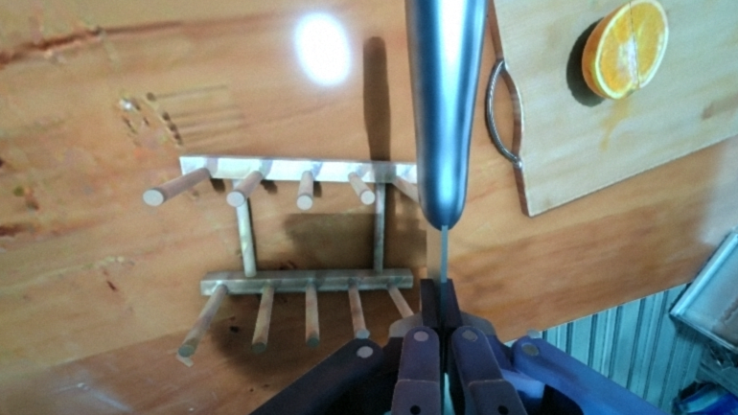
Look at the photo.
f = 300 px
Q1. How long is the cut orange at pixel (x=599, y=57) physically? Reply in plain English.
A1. At its longest, the cut orange at pixel (x=599, y=57) measures roughly 69 millimetres.

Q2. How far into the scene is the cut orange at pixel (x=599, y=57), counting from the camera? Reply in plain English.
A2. The camera is separated from the cut orange at pixel (x=599, y=57) by 265 millimetres.

